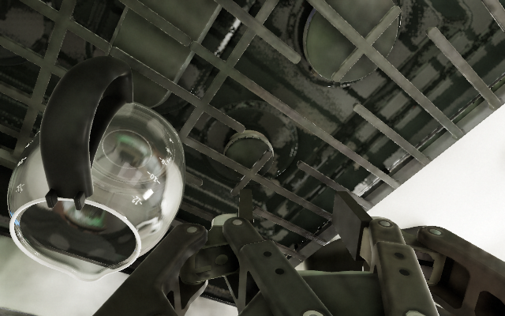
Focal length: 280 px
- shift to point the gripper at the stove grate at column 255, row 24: 15 millimeters left, then 121 millimeters up.
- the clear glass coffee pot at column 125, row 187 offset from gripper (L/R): 122 millimeters left.
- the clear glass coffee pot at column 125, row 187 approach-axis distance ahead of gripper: 57 millimeters.
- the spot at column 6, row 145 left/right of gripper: Left.
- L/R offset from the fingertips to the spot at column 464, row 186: 336 millimeters right.
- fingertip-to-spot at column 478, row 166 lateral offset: 340 millimeters right.
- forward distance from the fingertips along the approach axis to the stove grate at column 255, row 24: 143 millimeters.
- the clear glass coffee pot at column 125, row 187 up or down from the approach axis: Down.
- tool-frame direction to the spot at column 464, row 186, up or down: Down.
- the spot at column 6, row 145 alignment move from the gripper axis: 336 millimeters left, then 14 millimeters down.
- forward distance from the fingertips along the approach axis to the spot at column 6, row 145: 216 millimeters.
